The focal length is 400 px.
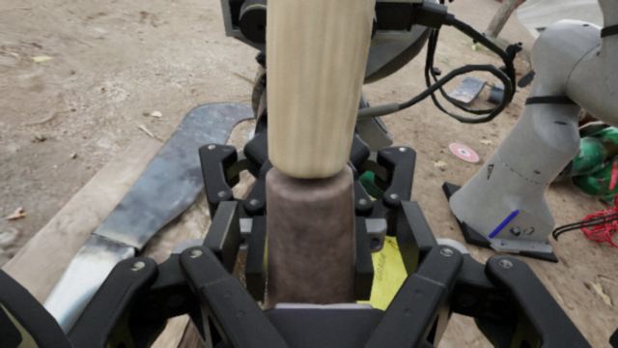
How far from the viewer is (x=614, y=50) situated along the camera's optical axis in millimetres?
555

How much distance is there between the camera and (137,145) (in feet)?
1.582

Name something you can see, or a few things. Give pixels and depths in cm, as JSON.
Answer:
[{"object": "pink disc", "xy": [453, 147], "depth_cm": 106.7}, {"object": "red coiled wire", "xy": [600, 229], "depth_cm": 88.6}]

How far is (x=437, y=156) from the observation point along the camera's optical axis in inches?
39.65

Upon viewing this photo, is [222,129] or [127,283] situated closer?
[127,283]

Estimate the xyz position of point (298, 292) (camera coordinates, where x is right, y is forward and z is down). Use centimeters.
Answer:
(-0.5, 17.8, 5.3)

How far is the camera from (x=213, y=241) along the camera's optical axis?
0.152m

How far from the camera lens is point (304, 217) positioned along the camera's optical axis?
0.159 metres

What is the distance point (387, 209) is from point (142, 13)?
1.117m

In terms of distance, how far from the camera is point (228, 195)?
21.6cm

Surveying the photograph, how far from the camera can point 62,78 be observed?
735 millimetres

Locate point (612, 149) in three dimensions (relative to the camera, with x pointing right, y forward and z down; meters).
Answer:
(0.783, 1.027, -0.063)

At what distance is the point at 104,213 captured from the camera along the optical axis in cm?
39.0

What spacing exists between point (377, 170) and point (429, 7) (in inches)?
4.50

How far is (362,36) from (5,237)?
0.499m

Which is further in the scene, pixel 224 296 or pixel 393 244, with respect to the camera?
pixel 393 244

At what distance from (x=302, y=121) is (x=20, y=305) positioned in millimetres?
121

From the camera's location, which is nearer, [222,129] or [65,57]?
[222,129]
